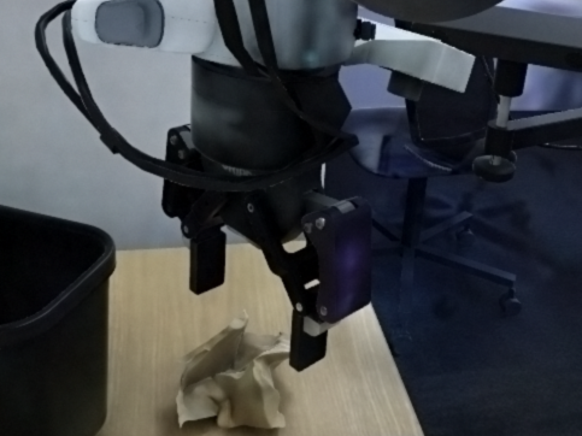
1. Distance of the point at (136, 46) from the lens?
14 inches.
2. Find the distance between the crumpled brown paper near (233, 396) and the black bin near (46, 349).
7 inches.
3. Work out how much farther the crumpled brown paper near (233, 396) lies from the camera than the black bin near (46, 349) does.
5 inches.
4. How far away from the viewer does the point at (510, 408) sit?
72 inches.
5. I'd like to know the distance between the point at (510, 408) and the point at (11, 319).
58 inches.
